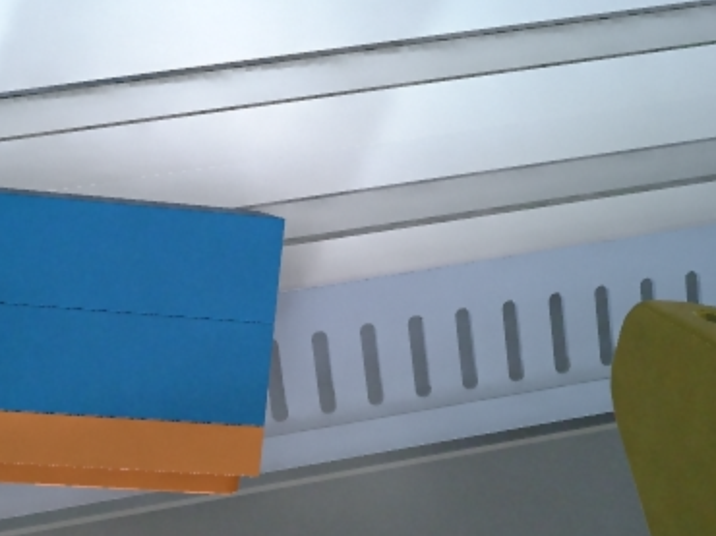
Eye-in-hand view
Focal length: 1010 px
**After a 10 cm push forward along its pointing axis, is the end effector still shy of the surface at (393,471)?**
Nope.

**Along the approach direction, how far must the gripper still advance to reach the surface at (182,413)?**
4.5 cm.

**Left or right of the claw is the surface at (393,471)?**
Right.

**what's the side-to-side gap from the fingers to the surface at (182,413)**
Left 0.9 cm.

